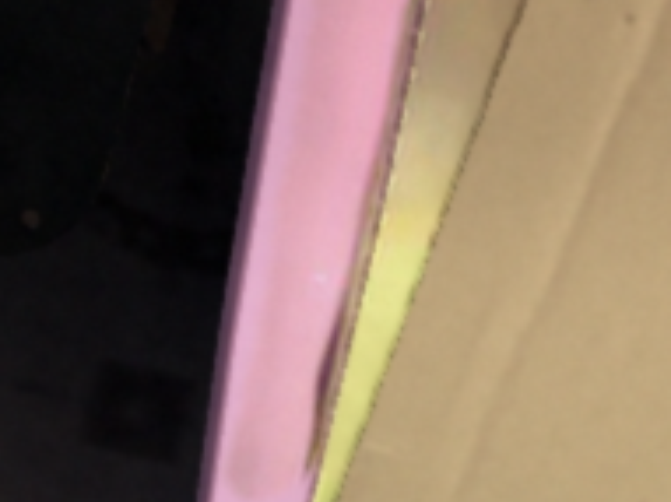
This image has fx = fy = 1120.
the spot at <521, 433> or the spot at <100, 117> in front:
spot at <521, 433>
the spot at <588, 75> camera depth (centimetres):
21
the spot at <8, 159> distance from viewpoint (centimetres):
68
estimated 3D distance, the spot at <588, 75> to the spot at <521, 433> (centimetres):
8
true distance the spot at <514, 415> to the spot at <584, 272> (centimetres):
3
